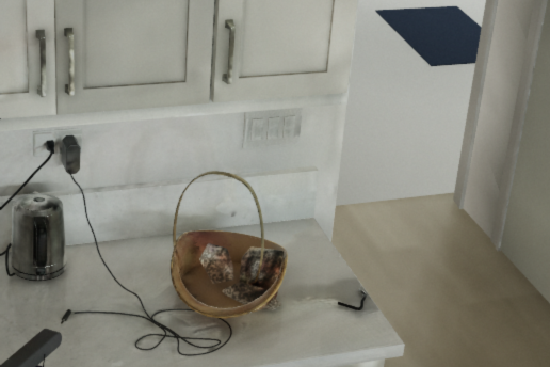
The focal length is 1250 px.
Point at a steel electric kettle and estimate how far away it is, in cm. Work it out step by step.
Location: (45, 223)
Endpoints: (38, 193), (38, 274)
Span in the image = 274 - 193 = 81 px
True span ≈ 20.5 cm
Distance = focal length × true span / span in the image = 1250 × 20.5 / 81 = 316.4 cm
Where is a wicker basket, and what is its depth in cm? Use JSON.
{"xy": [206, 297], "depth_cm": 314.4}
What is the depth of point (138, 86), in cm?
281.2
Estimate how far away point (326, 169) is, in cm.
352.4
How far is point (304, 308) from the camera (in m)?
3.153
